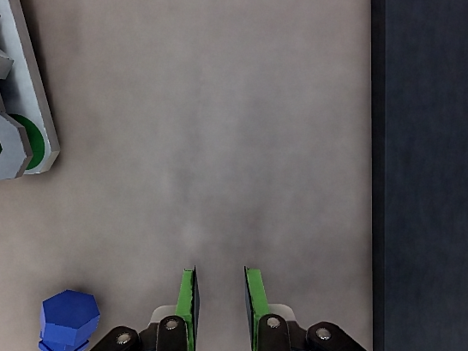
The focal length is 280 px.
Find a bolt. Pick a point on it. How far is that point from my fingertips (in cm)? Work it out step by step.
Where the fingertips would meet: at (221, 285), depth: about 16.1 cm
Bolt: at (63, 335), depth: about 16.0 cm
Ahead = object depth - fingertip depth = 16.0 - 16.1 = -0.1 cm
Right of the fingertips: about -9.0 cm
Down from the fingertips: about 2.9 cm
Straight-line distance = sqrt(ahead^2 + right^2 + down^2) = sqrt((-0.1)^2 + (-9.0)^2 + 2.9^2) = 9.5 cm
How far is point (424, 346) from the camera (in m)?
0.166
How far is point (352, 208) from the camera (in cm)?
16.6
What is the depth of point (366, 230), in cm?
16.8
